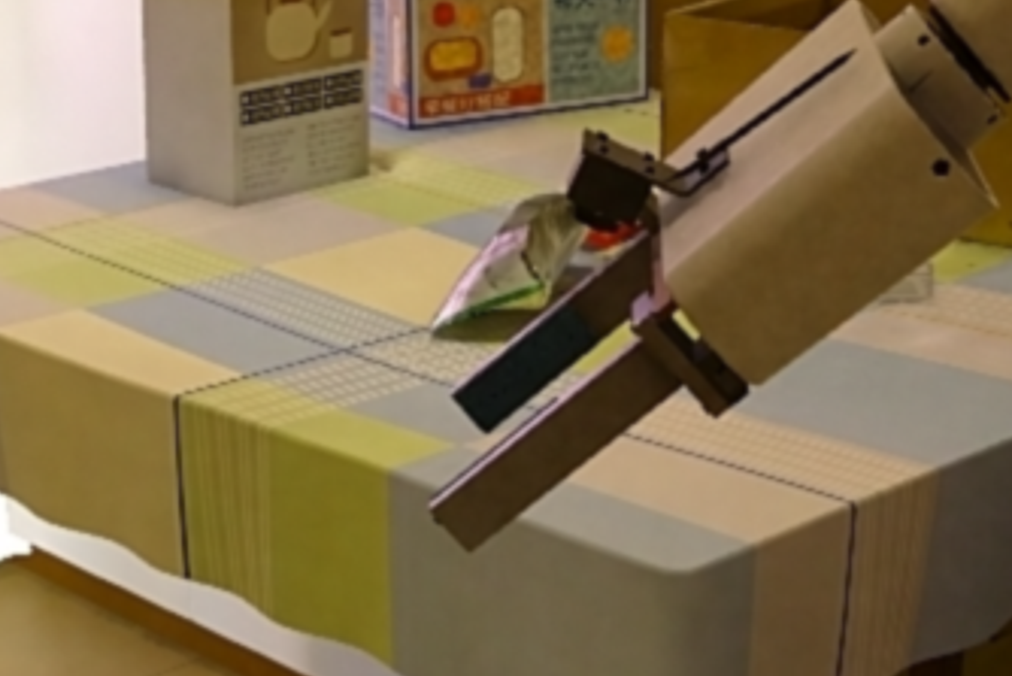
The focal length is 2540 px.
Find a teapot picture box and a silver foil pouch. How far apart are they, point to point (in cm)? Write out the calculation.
Teapot picture box: at (216, 86), depth ≈ 181.6 cm
Silver foil pouch: at (519, 280), depth ≈ 153.0 cm
Gap in the image plane ≈ 24.5 cm
Depth gap = 181.6 − 153.0 = 28.6 cm
Total distance = √(gap in the image plane² + depth gap²) = √(24.5² + 28.6²) = 37.7 cm
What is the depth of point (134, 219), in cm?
180.4
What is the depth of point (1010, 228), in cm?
168.4
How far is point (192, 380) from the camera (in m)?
1.461
